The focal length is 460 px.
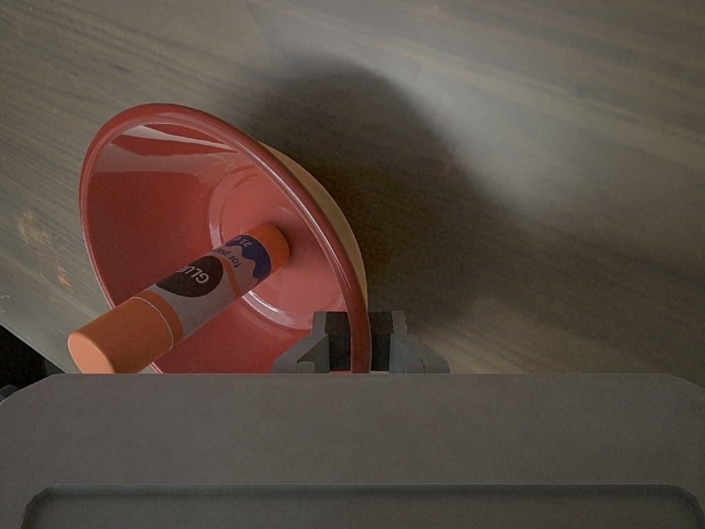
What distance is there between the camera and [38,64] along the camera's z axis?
293mm

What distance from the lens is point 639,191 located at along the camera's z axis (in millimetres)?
168

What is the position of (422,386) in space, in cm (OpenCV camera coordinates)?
(2.0, 3.4, 12.8)

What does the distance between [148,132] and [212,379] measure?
0.359ft

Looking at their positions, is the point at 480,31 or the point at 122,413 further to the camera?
the point at 480,31

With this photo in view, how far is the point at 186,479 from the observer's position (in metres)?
0.103

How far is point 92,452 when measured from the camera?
0.110m

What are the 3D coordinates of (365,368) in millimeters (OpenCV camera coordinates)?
(5, 38, 168)

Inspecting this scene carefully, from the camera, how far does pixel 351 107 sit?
0.206 meters

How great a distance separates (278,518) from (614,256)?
0.512 feet

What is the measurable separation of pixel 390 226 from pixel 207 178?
0.097m

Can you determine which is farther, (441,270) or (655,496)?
(441,270)

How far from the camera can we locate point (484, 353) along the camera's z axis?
0.745ft

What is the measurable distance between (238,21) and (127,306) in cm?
14.0

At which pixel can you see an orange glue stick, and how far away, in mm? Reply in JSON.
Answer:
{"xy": [225, 275], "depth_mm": 199}

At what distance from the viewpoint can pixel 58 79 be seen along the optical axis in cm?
29.0

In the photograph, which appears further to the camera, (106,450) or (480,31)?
(480,31)

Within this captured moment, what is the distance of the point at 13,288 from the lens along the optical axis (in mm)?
444
